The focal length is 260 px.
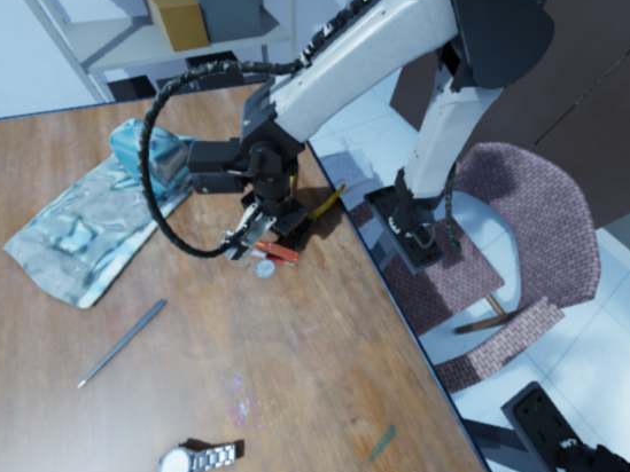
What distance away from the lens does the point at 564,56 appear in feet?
3.260

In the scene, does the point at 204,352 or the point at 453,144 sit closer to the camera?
the point at 453,144

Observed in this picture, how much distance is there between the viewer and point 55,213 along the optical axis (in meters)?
0.516

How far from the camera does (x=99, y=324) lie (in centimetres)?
45.6

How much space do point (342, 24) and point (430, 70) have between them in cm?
174.0

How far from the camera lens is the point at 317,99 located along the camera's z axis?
0.835 feet

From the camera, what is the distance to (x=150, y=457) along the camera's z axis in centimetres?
38.4

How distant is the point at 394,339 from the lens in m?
0.468

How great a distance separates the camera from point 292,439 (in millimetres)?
398

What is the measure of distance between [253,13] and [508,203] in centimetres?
147.7

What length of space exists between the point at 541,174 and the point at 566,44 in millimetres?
733

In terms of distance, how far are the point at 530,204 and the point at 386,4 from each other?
0.923 m

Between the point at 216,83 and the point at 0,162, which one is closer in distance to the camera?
the point at 0,162

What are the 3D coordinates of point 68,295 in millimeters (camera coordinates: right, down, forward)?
(-402, 95, 470)

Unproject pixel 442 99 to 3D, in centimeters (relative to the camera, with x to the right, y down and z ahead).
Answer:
(14.6, -15.7, 27.7)

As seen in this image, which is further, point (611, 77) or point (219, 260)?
point (611, 77)

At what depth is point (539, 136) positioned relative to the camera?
1200 mm

